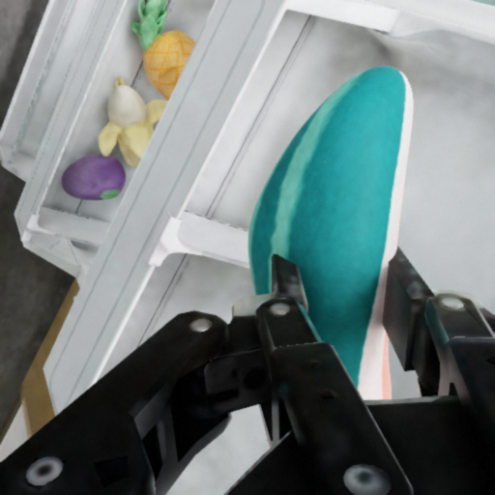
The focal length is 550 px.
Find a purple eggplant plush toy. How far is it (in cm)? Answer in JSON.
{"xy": [98, 184], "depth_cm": 73.6}
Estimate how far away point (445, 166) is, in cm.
43.4
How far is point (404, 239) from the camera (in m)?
0.45
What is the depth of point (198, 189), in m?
0.49
